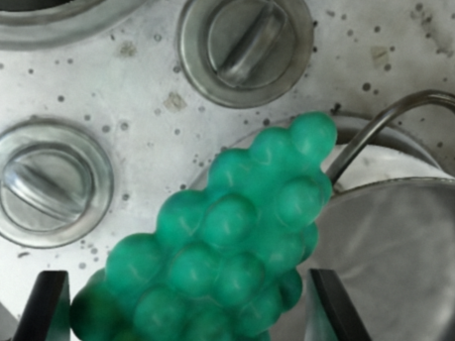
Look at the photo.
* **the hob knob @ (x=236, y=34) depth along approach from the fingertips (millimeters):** 112
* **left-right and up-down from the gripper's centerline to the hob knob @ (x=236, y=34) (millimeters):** right 21, then up 49
